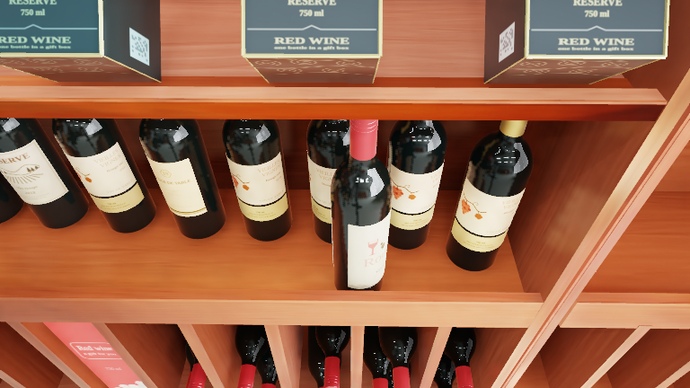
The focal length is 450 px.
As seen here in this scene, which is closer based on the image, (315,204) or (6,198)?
(315,204)

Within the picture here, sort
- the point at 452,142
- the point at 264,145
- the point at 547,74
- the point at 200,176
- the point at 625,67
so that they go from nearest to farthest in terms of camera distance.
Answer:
the point at 625,67
the point at 547,74
the point at 264,145
the point at 200,176
the point at 452,142

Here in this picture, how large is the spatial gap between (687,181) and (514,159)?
444mm

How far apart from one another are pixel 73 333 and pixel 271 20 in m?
0.630

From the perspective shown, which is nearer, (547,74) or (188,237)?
(547,74)

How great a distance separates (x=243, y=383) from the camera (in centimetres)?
80.3

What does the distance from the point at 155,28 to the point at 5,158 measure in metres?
0.366

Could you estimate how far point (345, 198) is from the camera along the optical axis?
0.478 meters

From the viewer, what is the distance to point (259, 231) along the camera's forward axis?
0.672m

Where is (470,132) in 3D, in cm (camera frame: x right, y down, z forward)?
(18.6, -9.1, 67.3)

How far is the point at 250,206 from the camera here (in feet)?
2.076

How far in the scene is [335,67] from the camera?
0.340 m

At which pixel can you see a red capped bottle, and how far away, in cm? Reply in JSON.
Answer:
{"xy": [367, 225], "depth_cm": 50.0}

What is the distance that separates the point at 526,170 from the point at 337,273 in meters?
0.267

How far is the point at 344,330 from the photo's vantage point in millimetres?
852

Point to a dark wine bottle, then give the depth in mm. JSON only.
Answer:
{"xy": [248, 146], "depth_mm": 552}

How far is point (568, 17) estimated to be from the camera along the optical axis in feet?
0.989

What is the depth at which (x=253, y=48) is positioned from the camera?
0.305 metres

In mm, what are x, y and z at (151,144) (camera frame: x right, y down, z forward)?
(-238, -61, 557)
